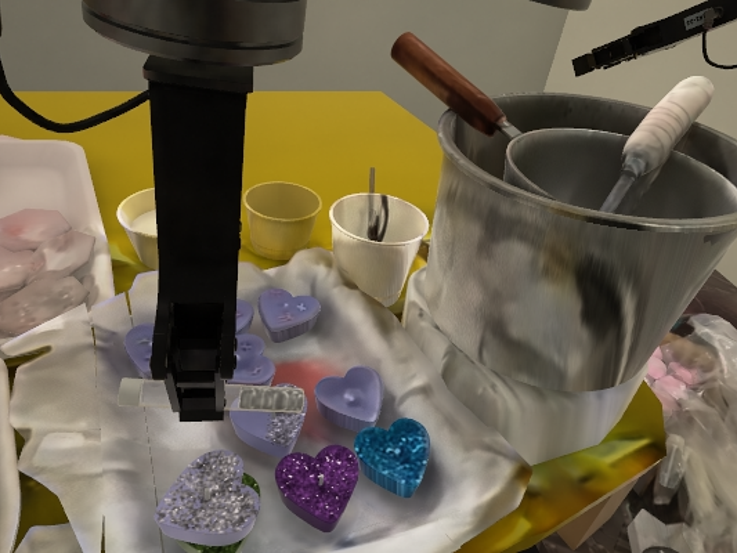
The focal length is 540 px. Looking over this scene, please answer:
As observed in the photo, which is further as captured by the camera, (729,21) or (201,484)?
(729,21)

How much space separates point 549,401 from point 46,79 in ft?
5.612

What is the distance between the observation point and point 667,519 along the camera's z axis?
2.486 feet

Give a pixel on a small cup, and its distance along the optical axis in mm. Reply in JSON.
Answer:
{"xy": [285, 234], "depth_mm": 384}

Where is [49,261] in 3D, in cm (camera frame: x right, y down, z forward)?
(-20.0, -0.9, 35.0)

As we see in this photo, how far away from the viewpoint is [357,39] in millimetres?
1664

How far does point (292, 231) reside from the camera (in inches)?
15.10

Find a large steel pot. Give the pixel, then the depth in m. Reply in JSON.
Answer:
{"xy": [585, 285], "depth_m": 0.216}

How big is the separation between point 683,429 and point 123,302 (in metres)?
0.753

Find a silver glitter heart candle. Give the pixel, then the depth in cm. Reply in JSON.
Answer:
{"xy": [199, 509], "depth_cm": 21.1}

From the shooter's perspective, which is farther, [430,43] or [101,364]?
[430,43]

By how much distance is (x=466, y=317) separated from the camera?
10.25 inches

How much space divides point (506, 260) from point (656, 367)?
73.1 centimetres

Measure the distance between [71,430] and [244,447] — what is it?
0.244ft

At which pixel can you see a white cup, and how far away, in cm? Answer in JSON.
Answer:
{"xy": [365, 250], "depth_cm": 33.4}

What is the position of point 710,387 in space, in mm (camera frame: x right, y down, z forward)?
(502, 164, 771)

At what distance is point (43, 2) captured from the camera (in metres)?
1.423

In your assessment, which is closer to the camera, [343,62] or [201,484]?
[201,484]

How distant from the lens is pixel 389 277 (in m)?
0.351

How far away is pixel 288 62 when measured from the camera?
1.657m

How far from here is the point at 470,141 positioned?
11.98 inches
